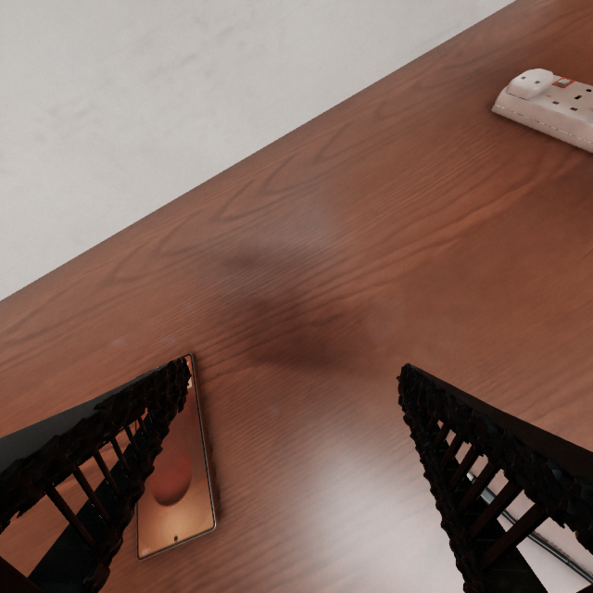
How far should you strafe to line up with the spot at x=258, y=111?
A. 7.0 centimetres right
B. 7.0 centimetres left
B.
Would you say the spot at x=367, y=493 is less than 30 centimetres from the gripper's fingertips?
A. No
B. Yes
B.
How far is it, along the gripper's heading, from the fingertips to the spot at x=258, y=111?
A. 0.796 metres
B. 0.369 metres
B.
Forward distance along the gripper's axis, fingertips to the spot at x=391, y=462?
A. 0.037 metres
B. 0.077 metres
A.
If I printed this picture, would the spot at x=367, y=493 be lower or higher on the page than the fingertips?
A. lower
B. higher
A.
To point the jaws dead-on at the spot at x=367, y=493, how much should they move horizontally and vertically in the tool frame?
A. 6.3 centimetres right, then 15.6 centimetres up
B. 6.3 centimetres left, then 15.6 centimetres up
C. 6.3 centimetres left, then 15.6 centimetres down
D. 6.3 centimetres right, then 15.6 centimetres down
D.
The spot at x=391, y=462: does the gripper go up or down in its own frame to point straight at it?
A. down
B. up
A.
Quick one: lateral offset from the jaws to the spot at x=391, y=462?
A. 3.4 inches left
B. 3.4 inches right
B.
